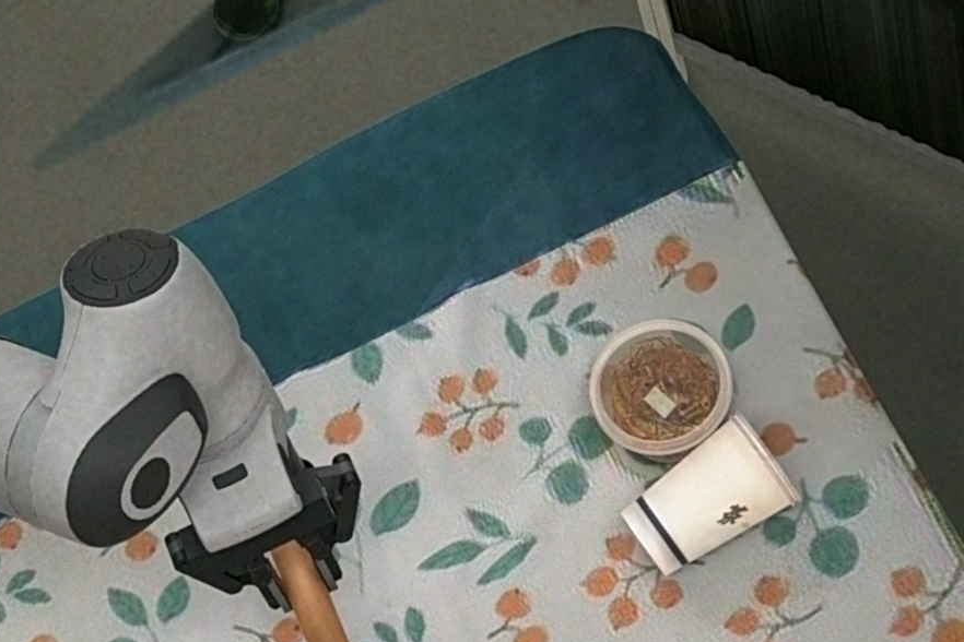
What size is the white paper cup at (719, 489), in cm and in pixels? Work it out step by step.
Actual span ≈ 10.4 cm
Edges: (642, 545), (771, 453)
Span in pixels = √((771 - 642)² + (545 - 453)²) = 158 px
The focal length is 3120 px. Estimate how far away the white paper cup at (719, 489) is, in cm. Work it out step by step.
Distance = focal length · actual span / span in pixels = 3120 · 10.4 / 158 = 205.4 cm
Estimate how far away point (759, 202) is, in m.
2.183
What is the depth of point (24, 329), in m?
2.268
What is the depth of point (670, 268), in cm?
217.7
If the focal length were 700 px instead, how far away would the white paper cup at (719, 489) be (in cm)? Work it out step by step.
Distance = focal length · actual span / span in pixels = 700 · 10.4 / 158 = 46.1 cm
